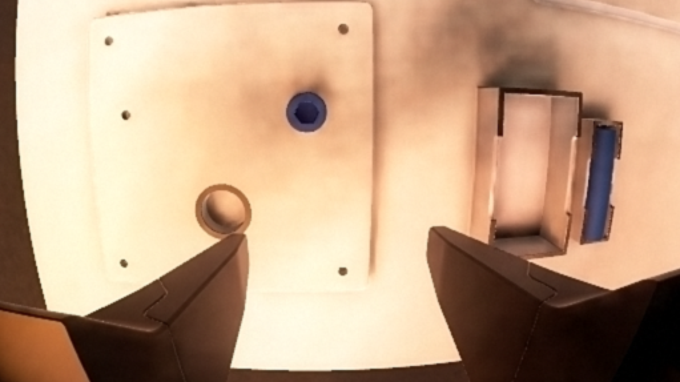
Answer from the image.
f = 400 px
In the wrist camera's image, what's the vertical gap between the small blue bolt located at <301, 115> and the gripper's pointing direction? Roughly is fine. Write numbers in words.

Up three centimetres

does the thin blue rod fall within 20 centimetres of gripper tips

Yes

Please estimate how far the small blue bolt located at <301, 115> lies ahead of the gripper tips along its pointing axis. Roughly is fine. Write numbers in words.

Three centimetres

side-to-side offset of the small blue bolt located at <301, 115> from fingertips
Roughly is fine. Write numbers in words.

Left one centimetre

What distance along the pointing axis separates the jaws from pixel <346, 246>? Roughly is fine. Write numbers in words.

Four centimetres

